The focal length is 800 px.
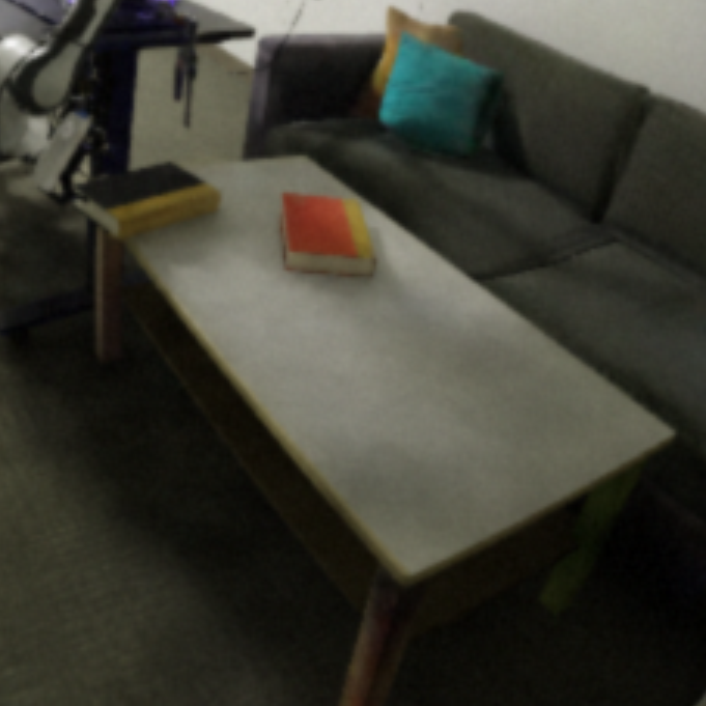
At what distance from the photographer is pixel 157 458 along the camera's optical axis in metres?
1.599

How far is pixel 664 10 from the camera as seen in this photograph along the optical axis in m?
1.895

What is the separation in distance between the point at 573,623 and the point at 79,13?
1346 mm

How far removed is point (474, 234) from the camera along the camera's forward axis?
1.796 m

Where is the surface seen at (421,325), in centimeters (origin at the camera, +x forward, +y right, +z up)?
(134.5, 11.5, 4.7)

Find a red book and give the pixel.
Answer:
(328,234)

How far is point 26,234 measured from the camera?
2210 millimetres

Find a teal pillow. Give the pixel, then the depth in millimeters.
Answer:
(418, 107), 1998 millimeters

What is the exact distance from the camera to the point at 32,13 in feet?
4.981

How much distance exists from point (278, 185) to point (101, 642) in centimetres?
100.9

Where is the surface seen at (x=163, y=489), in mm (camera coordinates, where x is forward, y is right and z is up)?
(1533, -369, -273)

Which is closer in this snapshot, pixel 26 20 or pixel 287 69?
pixel 26 20

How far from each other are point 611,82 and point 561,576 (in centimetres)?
120.4

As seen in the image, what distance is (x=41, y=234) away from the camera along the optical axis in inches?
87.66

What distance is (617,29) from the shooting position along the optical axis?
203.3 centimetres

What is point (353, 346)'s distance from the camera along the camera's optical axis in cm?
125.9

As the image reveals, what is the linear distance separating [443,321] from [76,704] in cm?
87.3

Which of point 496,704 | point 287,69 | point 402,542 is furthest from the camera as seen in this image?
point 287,69

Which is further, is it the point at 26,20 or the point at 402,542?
the point at 26,20
